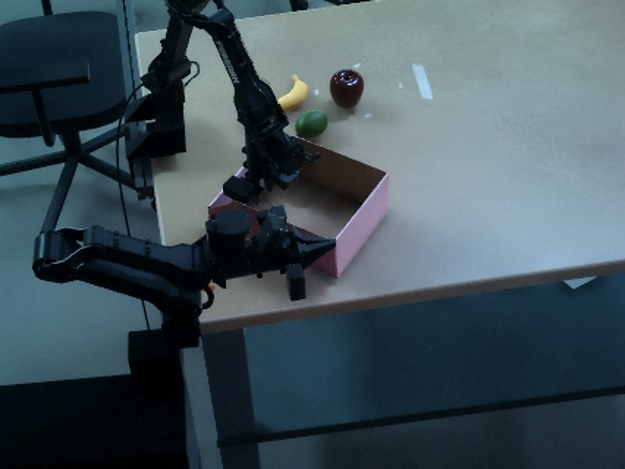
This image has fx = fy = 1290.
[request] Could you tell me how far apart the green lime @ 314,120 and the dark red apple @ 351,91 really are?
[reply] 0.11 m
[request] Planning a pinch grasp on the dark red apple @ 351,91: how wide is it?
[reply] 0.07 m
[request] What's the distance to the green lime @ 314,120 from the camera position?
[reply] 2.76 m
